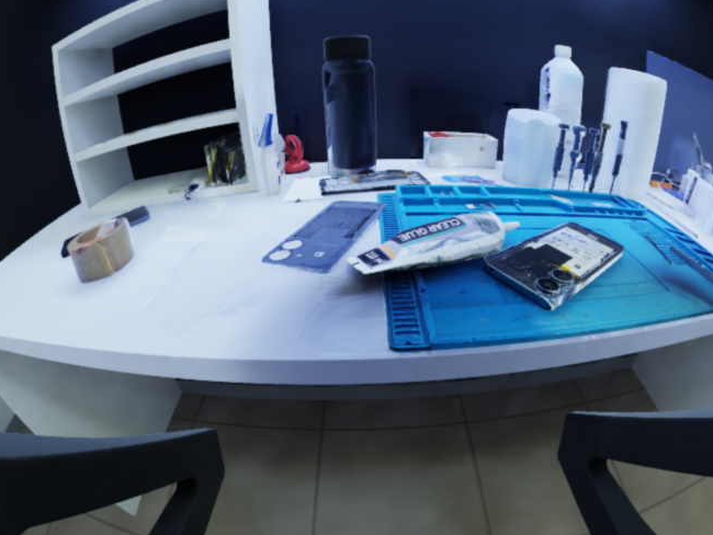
The range from the camera to the open phone at pixel (521, 270) is 256 mm.
Of the glue tube at pixel (473, 228) and the white glue bottle at pixel (267, 152), nearest the camera position is the glue tube.
The vector from the folded paper at pixel (705, 203) to the brown tape roll at pixel (113, 245) has a length of 877 mm.
In the real scene, the white glue bottle at pixel (267, 152) and the open phone at pixel (521, 270) are separated by 378 mm, point to point.
Of the phone back cover at pixel (327, 251) and the black thermos bottle at pixel (348, 83), the lower depth value goes to the phone back cover.
Measured point to point, the glue tube at pixel (473, 228) and the black thermos bottle at pixel (348, 83) are 320 mm apart.
Depth comparison of the brown tape roll at pixel (113, 245) and pixel (444, 462): the farther is pixel (444, 462).
